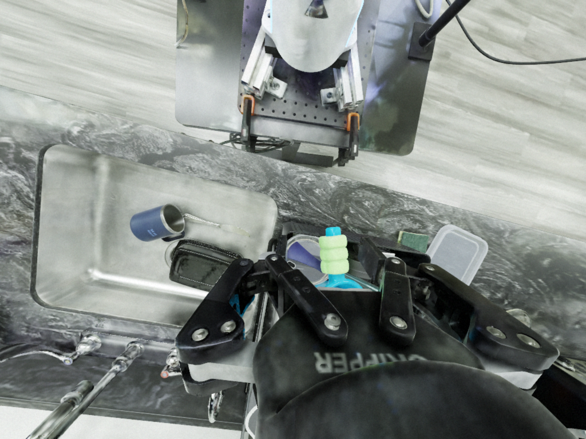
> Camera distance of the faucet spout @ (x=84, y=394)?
It's 255 millimeters away.
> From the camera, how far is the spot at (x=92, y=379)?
About 422 millimeters.
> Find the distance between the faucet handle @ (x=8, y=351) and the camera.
About 361 millimeters.
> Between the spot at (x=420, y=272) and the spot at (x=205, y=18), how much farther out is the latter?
Estimated 294 millimeters.
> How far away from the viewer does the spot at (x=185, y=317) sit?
Close to 518 millimeters.
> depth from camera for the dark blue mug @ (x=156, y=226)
Approximately 486 millimeters.
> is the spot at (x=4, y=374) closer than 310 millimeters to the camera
no
